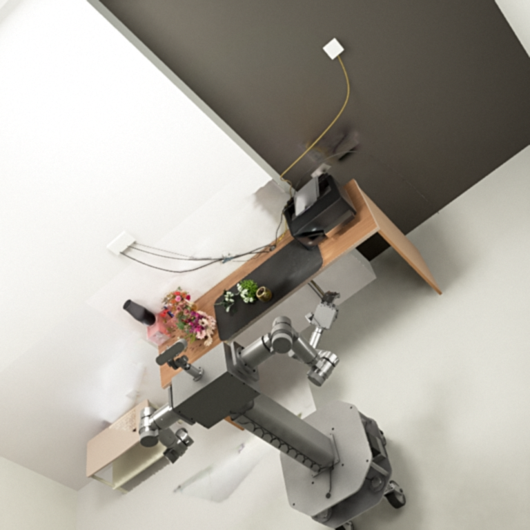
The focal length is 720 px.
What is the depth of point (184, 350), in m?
4.328
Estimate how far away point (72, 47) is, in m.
3.432
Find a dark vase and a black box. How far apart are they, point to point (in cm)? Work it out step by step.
Dark vase: pixel (148, 318), depth ≈ 447.4 cm
Black box: pixel (324, 212), depth ≈ 390.1 cm
Difference across the image ≈ 122.3 cm
Depth difference = 447.4 - 390.1 = 57.3 cm
Distance = √(difference across the image² + depth difference²) = √(122.3² + 57.3²) = 135.1 cm
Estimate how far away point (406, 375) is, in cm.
408.1
